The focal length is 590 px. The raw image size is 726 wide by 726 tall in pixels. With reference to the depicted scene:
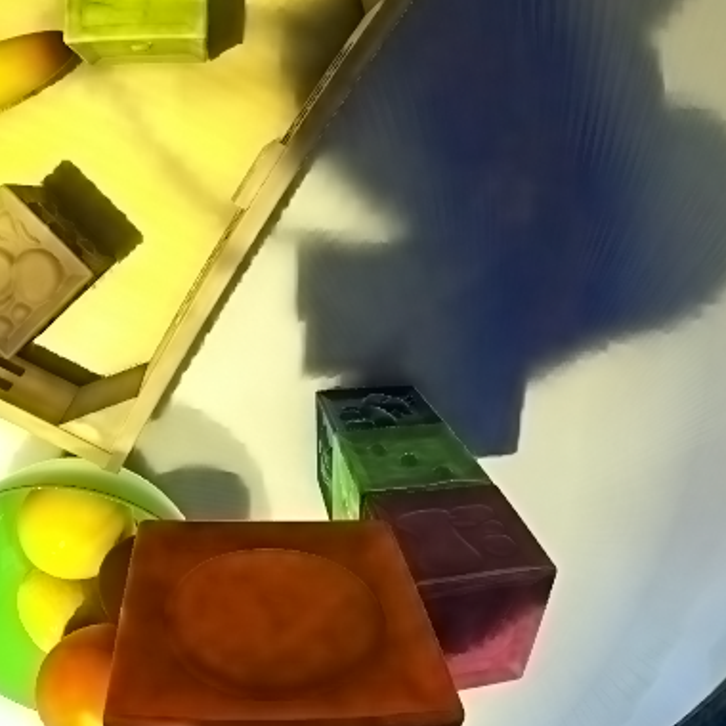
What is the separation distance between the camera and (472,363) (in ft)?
1.061

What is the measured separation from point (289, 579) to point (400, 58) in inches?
9.97

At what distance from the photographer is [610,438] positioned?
1.189ft

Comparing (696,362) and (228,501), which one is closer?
(228,501)

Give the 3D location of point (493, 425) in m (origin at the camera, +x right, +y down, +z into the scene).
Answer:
(0.077, 0.033, 0.339)

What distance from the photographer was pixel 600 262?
1.056 ft

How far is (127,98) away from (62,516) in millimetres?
199

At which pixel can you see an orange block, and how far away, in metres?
(335, 673), 0.081 metres

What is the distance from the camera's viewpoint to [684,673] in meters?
0.492

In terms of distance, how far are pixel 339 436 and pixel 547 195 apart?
0.173 meters

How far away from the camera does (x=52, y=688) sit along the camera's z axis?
0.201m

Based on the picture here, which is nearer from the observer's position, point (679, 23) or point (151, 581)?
point (151, 581)

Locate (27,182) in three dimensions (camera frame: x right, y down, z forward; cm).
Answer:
(-14.9, -9.3, 23.8)

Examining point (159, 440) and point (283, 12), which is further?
point (159, 440)

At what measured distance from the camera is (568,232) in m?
0.312

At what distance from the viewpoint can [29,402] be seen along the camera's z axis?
0.230 metres

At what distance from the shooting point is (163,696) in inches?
2.81

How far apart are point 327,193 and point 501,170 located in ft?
0.300
